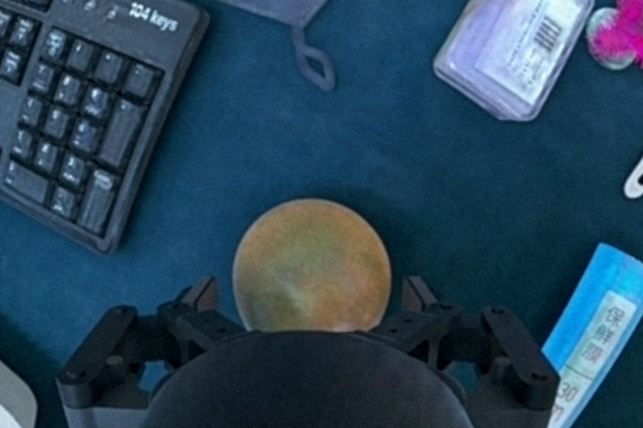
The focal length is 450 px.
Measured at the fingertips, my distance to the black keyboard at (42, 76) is 183mm.
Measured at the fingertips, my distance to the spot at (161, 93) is 123mm.
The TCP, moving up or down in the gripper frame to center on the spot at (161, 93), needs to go 96mm up.
